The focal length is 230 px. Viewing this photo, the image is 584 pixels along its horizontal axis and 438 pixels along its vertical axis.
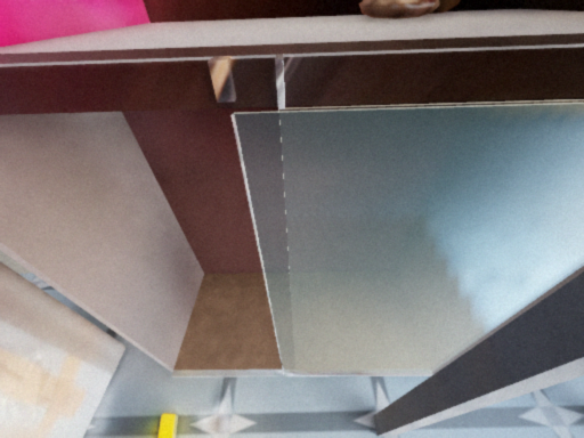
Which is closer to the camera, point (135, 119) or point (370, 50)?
point (370, 50)

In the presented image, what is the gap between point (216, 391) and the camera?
712 mm

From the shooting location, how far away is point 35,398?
525 mm

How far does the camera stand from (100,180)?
45.7 cm

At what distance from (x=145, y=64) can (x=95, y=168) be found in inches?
15.46

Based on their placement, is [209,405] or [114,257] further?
[209,405]

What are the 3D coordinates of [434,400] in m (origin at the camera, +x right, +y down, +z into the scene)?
(0.219, 0.281, 0.358)

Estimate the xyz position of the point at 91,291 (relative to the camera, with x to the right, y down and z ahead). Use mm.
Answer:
(-372, 135, 432)

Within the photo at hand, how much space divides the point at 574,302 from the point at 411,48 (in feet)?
0.734

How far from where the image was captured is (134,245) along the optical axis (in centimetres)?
54.6

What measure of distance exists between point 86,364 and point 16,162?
2.030 ft

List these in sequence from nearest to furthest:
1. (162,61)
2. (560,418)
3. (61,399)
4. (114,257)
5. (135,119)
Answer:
1. (162,61)
2. (114,257)
3. (135,119)
4. (61,399)
5. (560,418)

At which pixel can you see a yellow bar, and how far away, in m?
(171, 424), 0.640 m

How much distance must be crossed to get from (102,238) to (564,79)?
25.79 inches

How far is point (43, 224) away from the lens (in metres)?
0.352

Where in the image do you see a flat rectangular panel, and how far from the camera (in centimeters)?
(488, 234), 27.2 centimeters

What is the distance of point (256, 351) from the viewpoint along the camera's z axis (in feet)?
2.410

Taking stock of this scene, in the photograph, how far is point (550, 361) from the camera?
7.51 inches

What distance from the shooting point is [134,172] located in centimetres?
55.0
